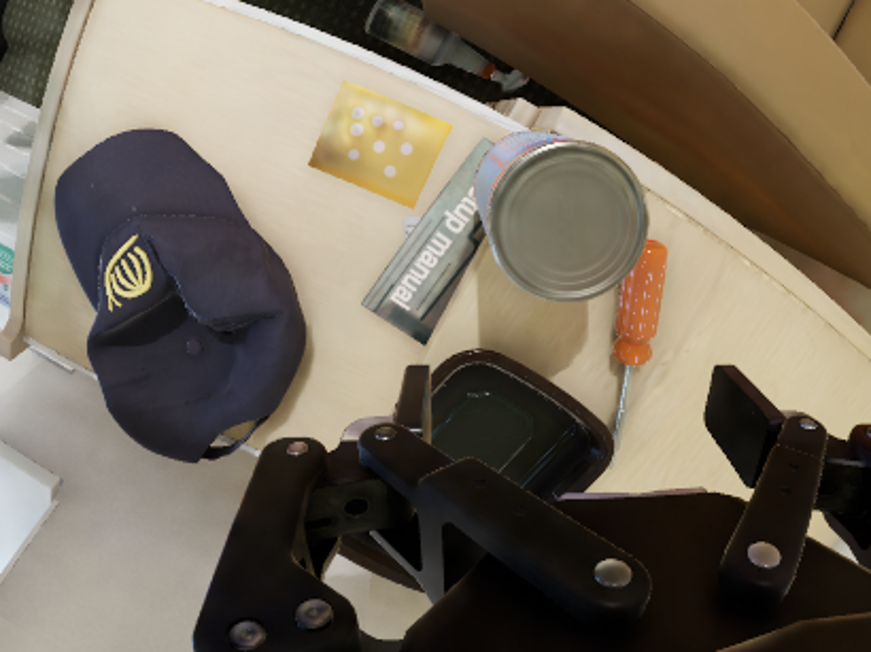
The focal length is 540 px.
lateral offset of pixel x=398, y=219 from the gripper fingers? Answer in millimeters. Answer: Left 82 mm.
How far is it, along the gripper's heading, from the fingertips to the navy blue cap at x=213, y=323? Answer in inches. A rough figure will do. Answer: 7 in.
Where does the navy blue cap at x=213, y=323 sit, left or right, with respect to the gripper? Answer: Left.
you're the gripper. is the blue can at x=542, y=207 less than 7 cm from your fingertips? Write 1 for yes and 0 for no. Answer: 0
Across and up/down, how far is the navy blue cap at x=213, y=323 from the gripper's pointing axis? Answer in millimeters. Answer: Left 213 mm / down 49 mm.
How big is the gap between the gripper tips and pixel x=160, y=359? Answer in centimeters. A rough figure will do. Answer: 36 cm.
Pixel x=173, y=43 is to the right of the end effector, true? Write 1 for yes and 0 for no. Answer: 0
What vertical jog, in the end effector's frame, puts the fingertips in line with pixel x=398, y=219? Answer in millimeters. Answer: Up 13 mm.
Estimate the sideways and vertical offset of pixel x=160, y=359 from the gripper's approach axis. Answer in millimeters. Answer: Left 281 mm / down 87 mm.
